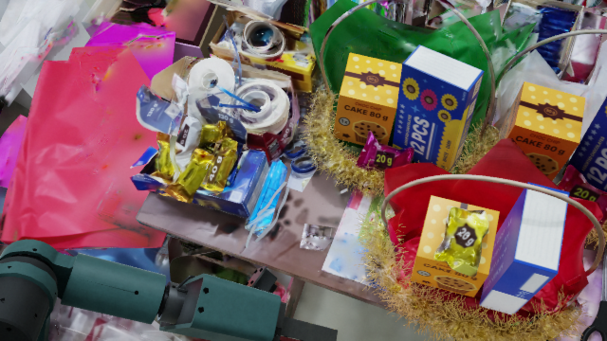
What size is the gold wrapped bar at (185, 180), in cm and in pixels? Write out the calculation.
Physical size ≈ 8.4 cm
Edges: (176, 199), (200, 150)
Apparent size = √((200 − 176)² + (199 − 150)²) = 55 px
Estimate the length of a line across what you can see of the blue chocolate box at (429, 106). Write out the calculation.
Physical size ≈ 10.4 cm
Edges: (398, 97), (471, 119)
Apparent size = √((471 − 398)² + (119 − 97)²) = 76 px
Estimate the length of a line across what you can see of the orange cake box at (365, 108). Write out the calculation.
Physical size ≈ 13.4 cm
Edges: (358, 143), (377, 58)
Apparent size = √((377 − 358)² + (143 − 58)²) = 87 px
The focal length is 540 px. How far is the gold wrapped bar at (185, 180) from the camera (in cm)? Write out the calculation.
Depth = focal length × physical size / apparent size = 540 × 8.4 / 55 = 82.5 cm
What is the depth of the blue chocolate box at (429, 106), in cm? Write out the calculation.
Depth = focal length × physical size / apparent size = 540 × 10.4 / 76 = 73.9 cm
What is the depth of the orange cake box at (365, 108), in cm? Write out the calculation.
Depth = focal length × physical size / apparent size = 540 × 13.4 / 87 = 83.2 cm
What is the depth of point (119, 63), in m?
1.341
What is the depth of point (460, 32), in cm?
82.5
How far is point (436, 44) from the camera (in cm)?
83.9
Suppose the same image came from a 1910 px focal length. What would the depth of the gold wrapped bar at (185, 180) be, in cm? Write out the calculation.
Depth = focal length × physical size / apparent size = 1910 × 8.4 / 55 = 291.7 cm
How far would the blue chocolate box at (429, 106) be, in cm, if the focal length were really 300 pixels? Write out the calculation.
Depth = focal length × physical size / apparent size = 300 × 10.4 / 76 = 41.1 cm
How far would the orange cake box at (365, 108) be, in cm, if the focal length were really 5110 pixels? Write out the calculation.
Depth = focal length × physical size / apparent size = 5110 × 13.4 / 87 = 787.1 cm
